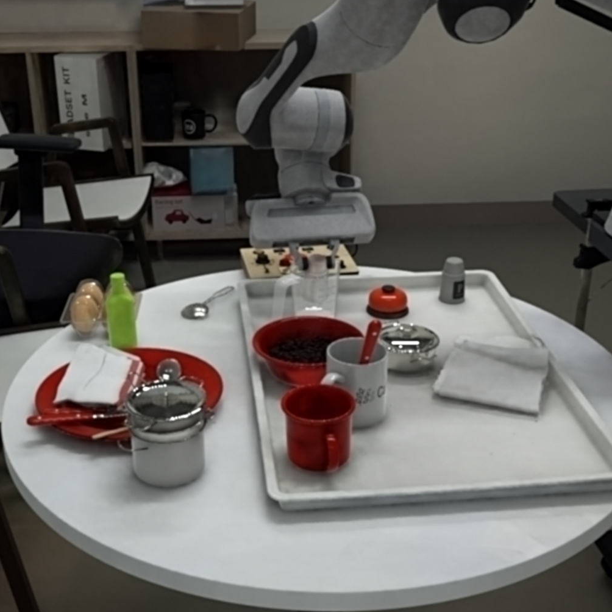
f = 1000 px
- Find out if the steel canister at pixel (x=172, y=463) is farther than 80 cm from the camera
Answer yes or no.
- yes
- Which is the more faraway one, the white napkin at pixel (x=504, y=376) or the red mug at pixel (x=331, y=425)?
- the white napkin
- I want to know how far the point at (x=602, y=384) is from the camera.
- 146 cm
- Which is more close to camera, the point at (x=192, y=417) or the point at (x=16, y=141)?
- the point at (x=192, y=417)
